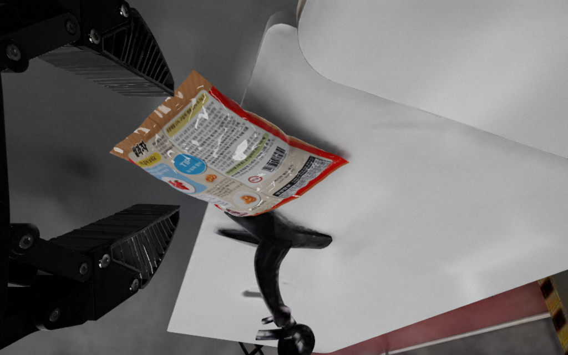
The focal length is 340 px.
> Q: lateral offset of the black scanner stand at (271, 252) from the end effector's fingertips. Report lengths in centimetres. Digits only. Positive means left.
-1.8
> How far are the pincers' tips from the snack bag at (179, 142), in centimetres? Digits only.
10.6
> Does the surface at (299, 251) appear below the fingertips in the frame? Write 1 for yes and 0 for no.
1
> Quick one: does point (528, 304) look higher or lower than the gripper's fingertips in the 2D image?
lower
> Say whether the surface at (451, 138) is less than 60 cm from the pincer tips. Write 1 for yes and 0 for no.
1
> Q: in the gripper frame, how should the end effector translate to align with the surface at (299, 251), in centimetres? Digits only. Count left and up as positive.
-5.1, -17.0
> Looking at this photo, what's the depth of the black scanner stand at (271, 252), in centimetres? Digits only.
48.9
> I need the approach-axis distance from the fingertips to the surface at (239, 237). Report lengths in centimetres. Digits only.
32.8
